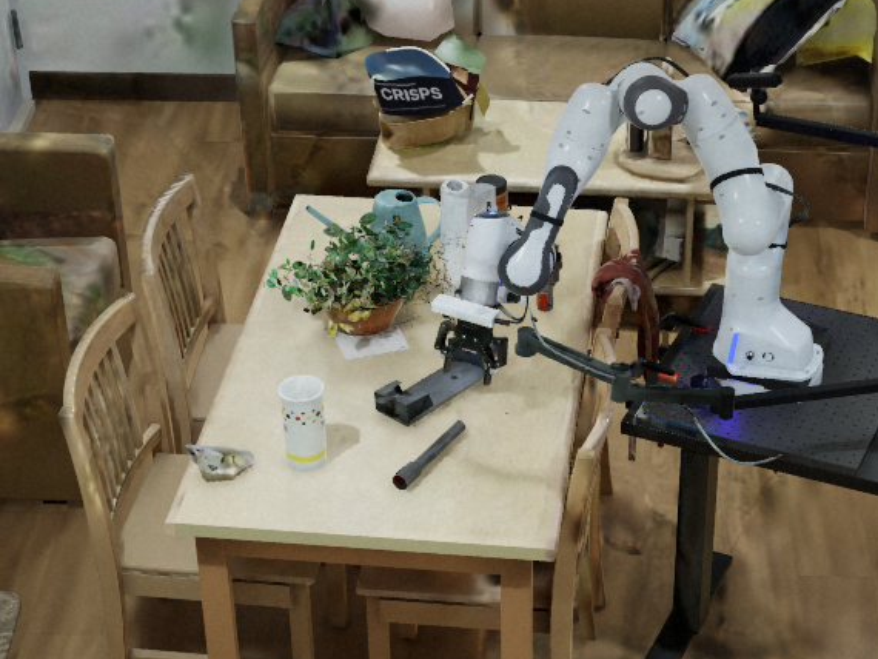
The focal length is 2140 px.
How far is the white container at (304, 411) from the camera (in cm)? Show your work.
Actual size ~ 19.2 cm
Opposite edges: (301, 375), (304, 472)
Apparent size = sqrt((304 - 301)**2 + (472 - 375)**2) = 97 px
Distance = focal length * actual size / apparent size = 2140 * 19.2 / 97 = 423.6 cm
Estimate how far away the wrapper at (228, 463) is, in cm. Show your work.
Actual size ~ 11.4 cm
Opposite edges: (196, 463), (252, 463)
Apparent size = 252 - 196 = 56 px
Distance = focal length * actual size / apparent size = 2140 * 11.4 / 56 = 435.6 cm
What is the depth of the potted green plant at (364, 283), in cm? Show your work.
Actual size ~ 24.9 cm
Opposite edges: (321, 231), (394, 318)
Apparent size = sqrt((394 - 321)**2 + (318 - 231)**2) = 114 px
Distance = focal length * actual size / apparent size = 2140 * 24.9 / 114 = 467.4 cm
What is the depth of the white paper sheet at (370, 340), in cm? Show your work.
Actual size ~ 14.4 cm
Opposite edges: (339, 346), (403, 334)
Apparent size = sqrt((403 - 339)**2 + (346 - 334)**2) = 65 px
Distance = focal length * actual size / apparent size = 2140 * 14.4 / 65 = 474.1 cm
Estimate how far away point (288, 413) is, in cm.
415.0
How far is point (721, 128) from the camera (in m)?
4.08
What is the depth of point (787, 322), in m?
4.30
